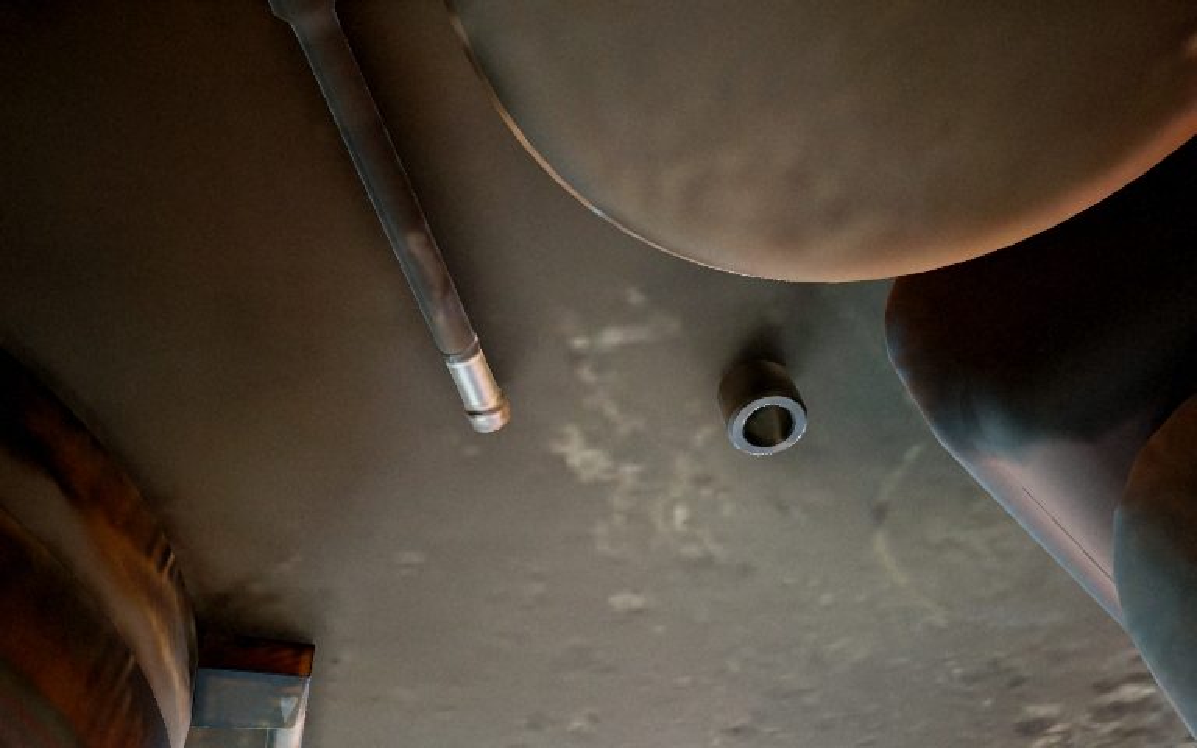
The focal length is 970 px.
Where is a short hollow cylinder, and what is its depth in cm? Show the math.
Position in the image: (762, 396)
Edge pixels: (743, 363), (779, 451)
Size in the image = √((779 - 743)² + (451 - 363)²) = 95 px
Real size ≈ 3.1 cm
Depth = focal length · real size / size in the image = 970 · 3.1 / 95 = 31.7 cm
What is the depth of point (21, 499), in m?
0.27
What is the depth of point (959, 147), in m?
0.14
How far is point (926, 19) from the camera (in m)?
0.12
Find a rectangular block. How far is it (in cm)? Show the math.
Position in the image: (228, 669)
Edge pixels: (194, 682), (306, 698)
Size in the image = √((306 - 194)² + (698 - 682)²) = 113 px
Real size ≈ 4.0 cm
Depth = focal length · real size / size in the image = 970 · 4.0 / 113 = 34.3 cm
